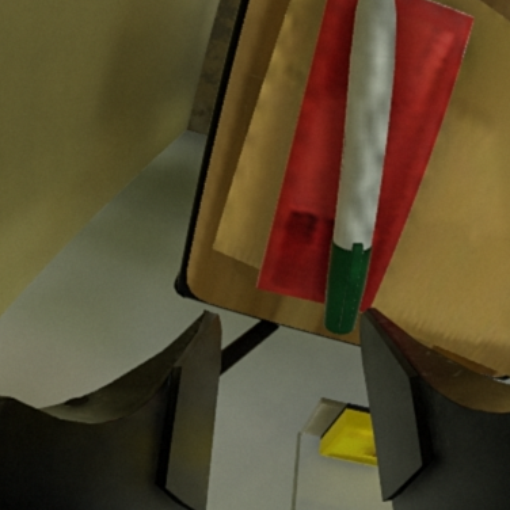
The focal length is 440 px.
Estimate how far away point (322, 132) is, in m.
0.163
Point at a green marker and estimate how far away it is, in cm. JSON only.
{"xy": [375, 42], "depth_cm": 13.1}
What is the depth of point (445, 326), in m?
0.229
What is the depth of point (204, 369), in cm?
11.9
